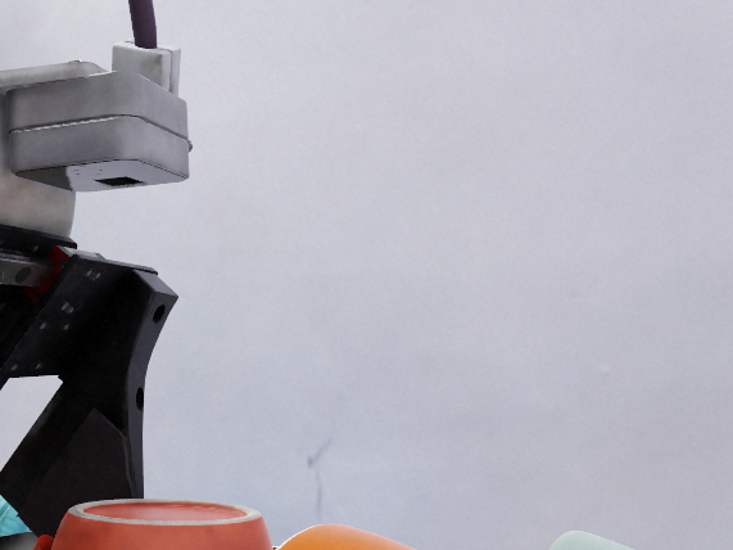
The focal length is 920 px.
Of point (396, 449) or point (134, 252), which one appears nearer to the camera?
point (396, 449)

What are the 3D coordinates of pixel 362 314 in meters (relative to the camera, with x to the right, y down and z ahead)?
(-0.004, 0.035, 0.805)

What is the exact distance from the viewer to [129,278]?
32.6 centimetres

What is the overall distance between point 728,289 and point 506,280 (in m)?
0.164

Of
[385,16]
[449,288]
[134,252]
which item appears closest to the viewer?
[449,288]

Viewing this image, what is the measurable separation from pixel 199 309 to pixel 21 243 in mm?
617

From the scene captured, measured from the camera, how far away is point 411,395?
2.534 ft

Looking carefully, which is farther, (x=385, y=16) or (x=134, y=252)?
(x=134, y=252)

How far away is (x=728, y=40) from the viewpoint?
0.691 m

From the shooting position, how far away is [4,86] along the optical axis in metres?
0.253

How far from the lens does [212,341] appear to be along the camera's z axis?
34.64 inches

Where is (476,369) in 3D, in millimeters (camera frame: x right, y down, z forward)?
(89, 77, 748)

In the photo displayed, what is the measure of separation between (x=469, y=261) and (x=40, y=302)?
51.0 cm

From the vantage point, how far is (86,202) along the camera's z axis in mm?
985

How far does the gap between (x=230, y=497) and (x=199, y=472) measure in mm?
44

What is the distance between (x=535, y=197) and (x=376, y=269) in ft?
0.491

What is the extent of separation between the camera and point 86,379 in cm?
32.7

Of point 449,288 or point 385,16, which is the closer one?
point 449,288

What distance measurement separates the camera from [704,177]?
68.6 cm

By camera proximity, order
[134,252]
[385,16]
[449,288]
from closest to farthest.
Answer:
[449,288] → [385,16] → [134,252]

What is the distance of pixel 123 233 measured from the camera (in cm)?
95.3

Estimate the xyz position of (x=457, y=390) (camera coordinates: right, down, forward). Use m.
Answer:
(0.074, 0.095, 0.753)

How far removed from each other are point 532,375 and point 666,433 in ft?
0.354
